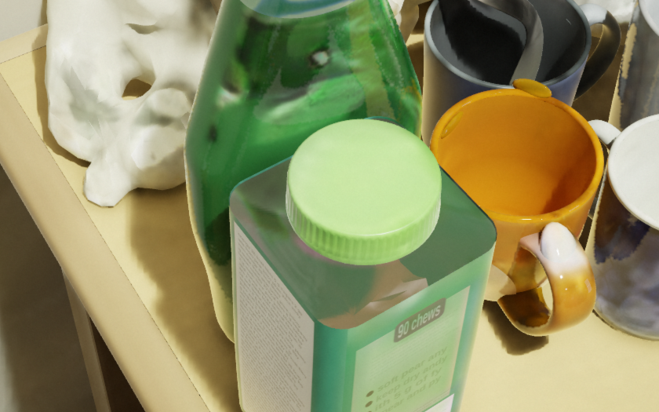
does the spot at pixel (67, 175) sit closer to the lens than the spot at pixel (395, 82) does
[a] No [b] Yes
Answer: a
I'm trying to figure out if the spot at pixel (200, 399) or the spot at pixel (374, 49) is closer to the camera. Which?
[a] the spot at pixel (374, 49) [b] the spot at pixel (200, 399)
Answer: a
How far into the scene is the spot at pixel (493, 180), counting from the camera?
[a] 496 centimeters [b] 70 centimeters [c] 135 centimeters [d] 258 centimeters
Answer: b
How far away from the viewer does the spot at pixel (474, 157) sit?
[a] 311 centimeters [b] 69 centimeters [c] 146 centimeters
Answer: b
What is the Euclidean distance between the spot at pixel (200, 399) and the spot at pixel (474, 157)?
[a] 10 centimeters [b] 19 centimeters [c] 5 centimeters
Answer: b
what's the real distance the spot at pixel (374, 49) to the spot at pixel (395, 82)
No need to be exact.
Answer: 3 centimeters
